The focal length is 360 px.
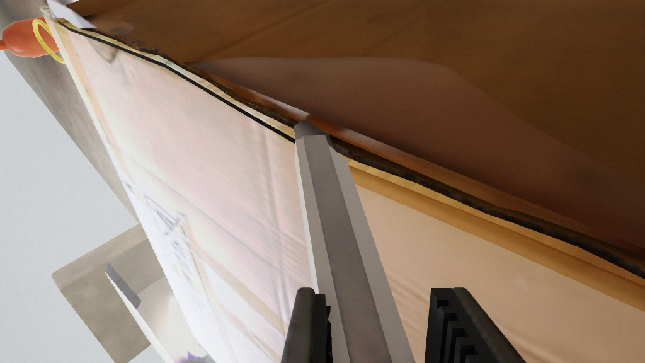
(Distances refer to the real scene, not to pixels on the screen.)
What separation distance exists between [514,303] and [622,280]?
0.034m

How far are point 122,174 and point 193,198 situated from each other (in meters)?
0.180

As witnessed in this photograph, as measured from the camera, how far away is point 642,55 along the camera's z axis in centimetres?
16.2

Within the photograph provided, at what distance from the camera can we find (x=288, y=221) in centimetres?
20.0

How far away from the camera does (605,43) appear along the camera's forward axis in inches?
6.90

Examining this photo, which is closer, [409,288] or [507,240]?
[507,240]

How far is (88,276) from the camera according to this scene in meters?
1.470

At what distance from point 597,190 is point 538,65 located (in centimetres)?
8.7

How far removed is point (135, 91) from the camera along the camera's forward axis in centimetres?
26.0

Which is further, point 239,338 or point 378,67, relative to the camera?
point 239,338

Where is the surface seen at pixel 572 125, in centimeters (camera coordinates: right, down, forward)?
(9.2, -2.1, 13.4)

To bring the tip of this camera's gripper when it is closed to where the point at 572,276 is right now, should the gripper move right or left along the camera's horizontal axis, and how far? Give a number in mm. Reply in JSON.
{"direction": "right", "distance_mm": 59}

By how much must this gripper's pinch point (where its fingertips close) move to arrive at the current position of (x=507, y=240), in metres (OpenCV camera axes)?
(0.044, -0.014, 0.036)

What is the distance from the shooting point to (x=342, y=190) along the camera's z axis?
117 mm

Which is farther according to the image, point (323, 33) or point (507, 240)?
point (323, 33)

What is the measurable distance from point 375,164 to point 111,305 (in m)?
1.794

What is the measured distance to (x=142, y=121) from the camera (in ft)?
0.921

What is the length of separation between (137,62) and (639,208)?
25.9 centimetres

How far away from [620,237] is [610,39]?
13.6 centimetres

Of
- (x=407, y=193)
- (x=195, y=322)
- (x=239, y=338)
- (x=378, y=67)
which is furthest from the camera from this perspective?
(x=195, y=322)

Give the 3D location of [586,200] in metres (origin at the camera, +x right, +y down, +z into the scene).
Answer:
(0.076, 0.006, 0.104)

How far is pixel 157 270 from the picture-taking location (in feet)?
4.180

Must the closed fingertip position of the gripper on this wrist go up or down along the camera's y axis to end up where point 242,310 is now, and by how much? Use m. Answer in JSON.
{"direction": "down", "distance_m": 0.094}

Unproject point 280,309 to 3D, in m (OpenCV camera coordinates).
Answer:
(-0.032, 0.098, 0.278)

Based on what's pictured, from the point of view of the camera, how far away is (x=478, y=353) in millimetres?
54

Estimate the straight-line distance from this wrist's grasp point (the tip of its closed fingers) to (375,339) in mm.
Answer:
7

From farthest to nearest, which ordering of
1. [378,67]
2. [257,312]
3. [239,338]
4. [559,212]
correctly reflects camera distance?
1. [239,338]
2. [257,312]
3. [378,67]
4. [559,212]
